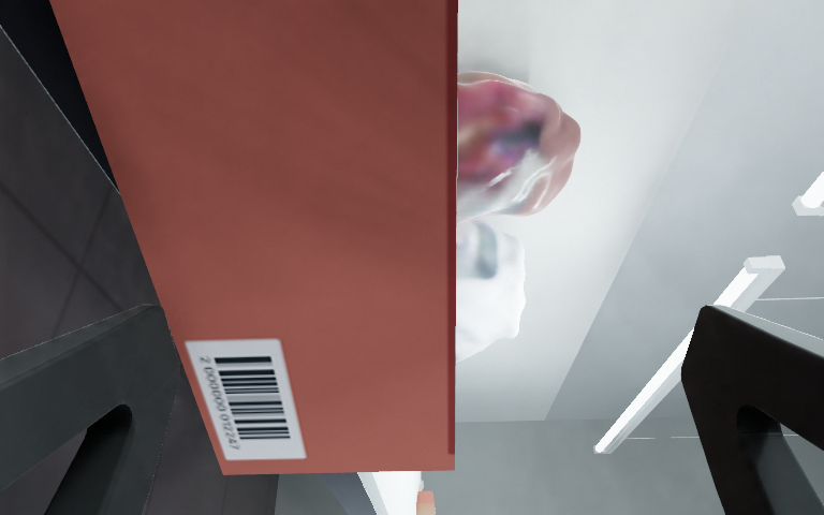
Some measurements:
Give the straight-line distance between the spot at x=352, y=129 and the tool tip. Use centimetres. roughly 3.4 cm
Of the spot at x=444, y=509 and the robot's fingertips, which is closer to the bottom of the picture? The spot at x=444, y=509 is nearer the bottom of the picture than the robot's fingertips.
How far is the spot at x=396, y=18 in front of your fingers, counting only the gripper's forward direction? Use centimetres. 1.3 cm more.
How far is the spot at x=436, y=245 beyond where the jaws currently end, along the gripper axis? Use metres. 0.014 m along the approach axis.
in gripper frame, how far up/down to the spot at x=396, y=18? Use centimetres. It's 4.4 cm up in the gripper's frame.
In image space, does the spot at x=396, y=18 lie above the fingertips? Yes.
